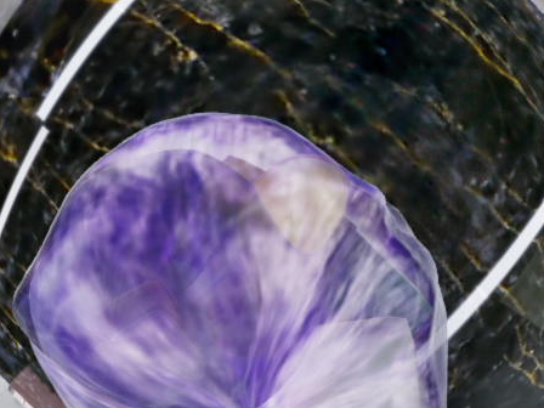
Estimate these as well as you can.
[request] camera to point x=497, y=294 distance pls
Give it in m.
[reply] 0.197 metres
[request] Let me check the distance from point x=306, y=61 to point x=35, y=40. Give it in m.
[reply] 0.218 metres
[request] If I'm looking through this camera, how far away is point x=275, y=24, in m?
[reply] 0.187 metres
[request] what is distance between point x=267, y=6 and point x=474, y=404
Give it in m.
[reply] 0.356 metres
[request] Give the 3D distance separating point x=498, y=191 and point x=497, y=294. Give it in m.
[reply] 0.079 metres
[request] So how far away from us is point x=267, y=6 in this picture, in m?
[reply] 0.186 metres
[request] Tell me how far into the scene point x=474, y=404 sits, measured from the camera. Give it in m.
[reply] 0.207 metres
